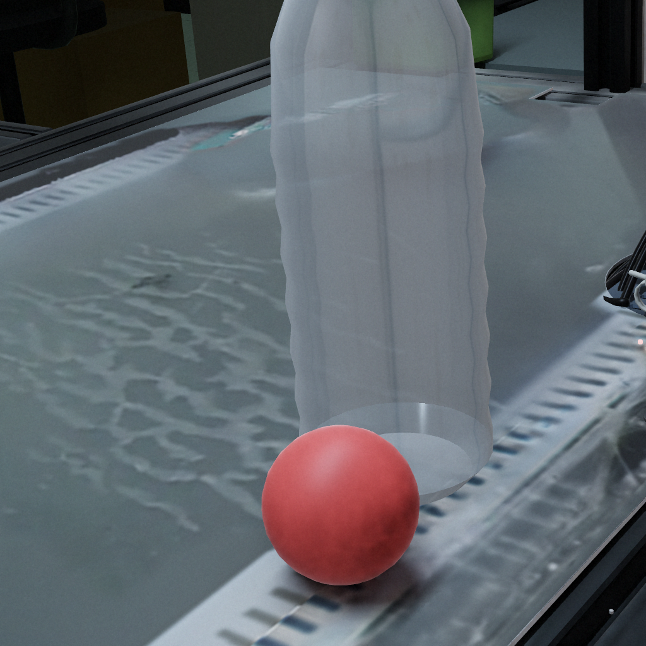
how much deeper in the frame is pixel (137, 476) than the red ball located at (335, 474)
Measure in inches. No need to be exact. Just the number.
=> 3
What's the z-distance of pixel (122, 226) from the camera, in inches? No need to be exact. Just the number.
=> 26
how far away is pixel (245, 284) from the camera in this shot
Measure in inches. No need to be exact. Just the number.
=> 22
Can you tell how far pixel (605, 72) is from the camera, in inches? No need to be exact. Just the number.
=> 34
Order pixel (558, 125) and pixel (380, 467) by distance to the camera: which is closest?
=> pixel (380, 467)
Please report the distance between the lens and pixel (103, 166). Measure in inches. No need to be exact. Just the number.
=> 30
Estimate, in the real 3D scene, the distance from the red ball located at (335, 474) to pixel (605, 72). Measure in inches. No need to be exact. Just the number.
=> 23
